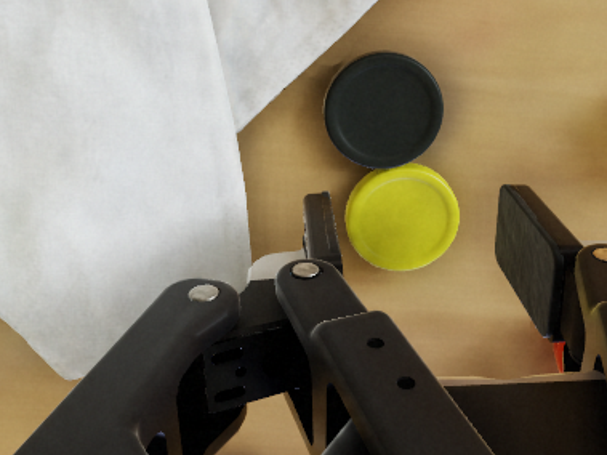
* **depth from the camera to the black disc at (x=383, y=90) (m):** 0.175
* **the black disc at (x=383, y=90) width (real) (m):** 0.031
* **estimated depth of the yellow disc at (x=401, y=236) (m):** 0.189
